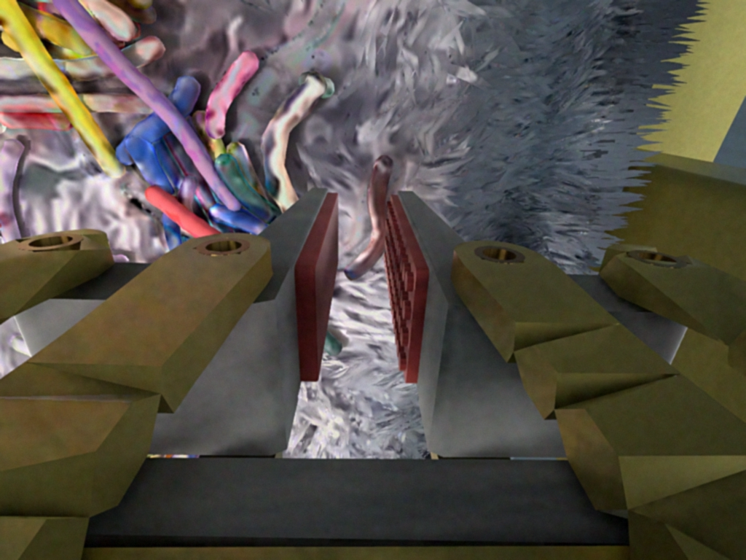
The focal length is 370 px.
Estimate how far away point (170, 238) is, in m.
0.138
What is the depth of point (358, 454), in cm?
20.1
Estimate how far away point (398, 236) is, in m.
0.074
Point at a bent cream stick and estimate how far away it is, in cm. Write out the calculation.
Location: (288, 117)
Edges: (272, 198), (301, 84)
Size in pixels = sqrt((301 - 272)^2 + (198 - 84)^2) = 118 px
Physical size ≈ 3.8 cm
Distance from the camera = focal length * physical size / size in pixels = 370 * 3.8 / 118 = 11.9 cm
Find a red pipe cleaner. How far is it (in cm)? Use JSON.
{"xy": [198, 229], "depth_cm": 12.9}
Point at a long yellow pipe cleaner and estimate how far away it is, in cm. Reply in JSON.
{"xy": [9, 19], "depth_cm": 10.2}
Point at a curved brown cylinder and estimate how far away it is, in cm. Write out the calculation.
Location: (374, 250)
Edges: (359, 277), (392, 159)
Size in pixels = sqrt((392 - 359)^2 + (277 - 159)^2) = 123 px
Physical size ≈ 4.7 cm
Distance from the camera = focal length * physical size / size in pixels = 370 * 4.7 / 123 = 14.1 cm
